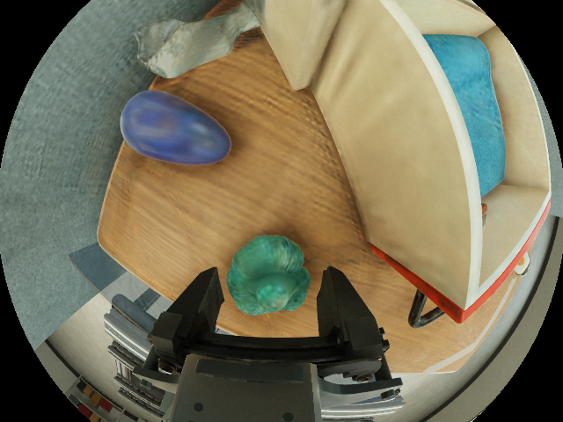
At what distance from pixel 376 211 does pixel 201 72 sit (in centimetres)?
14.3

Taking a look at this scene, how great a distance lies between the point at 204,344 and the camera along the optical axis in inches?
2.46

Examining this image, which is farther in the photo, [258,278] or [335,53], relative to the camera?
[258,278]

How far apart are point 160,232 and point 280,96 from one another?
124 millimetres

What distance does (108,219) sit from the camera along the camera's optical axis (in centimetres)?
12.1

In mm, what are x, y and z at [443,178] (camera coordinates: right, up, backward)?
(43, 9, -39)

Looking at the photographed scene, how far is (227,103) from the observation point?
0.360 feet

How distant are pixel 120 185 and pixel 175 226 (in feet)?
0.203

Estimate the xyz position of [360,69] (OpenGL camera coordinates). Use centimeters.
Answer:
(2.8, 5.0, -5.2)

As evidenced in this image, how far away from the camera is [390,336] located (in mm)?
140

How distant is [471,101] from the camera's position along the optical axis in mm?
62

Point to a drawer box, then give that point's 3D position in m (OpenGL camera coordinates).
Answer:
(292,28), at (0.005, 0.076, -0.057)

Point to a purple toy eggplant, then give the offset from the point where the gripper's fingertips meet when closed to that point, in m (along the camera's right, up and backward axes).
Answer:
(178,140), offset (-0.043, 0.074, 0.020)

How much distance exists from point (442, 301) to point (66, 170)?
22.7 centimetres

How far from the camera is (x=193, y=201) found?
0.119 meters

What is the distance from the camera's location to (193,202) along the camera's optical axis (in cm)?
11.9

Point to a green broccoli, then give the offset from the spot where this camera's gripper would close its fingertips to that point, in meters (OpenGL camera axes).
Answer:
(259, 265), offset (-0.005, 0.010, 0.002)

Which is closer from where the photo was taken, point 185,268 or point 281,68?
point 281,68

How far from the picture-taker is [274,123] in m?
0.112
